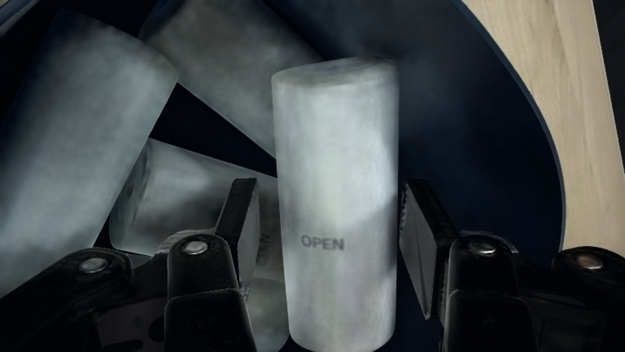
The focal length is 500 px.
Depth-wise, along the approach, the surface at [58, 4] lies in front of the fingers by 0.011 m.
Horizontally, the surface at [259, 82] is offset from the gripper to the left.
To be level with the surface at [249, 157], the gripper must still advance 0.033 m.
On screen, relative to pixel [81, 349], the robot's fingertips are higher.
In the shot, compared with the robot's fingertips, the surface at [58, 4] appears higher.
